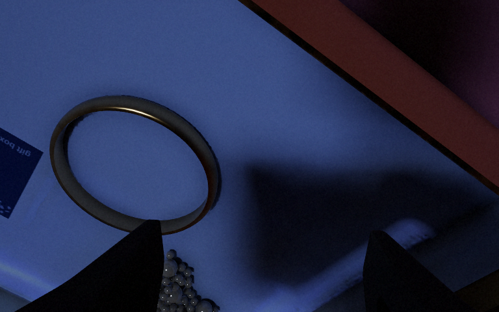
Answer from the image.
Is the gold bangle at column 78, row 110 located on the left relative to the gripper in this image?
Yes
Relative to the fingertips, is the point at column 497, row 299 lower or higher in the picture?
Lower
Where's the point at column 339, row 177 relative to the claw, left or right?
Right
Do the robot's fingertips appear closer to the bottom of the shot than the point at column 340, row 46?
Yes
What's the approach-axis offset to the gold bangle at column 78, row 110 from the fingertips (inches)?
2.4 in
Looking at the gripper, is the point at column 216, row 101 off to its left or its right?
Left
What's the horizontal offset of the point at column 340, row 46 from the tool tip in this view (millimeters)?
17 mm to the right
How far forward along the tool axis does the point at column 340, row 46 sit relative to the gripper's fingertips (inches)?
1.1 in
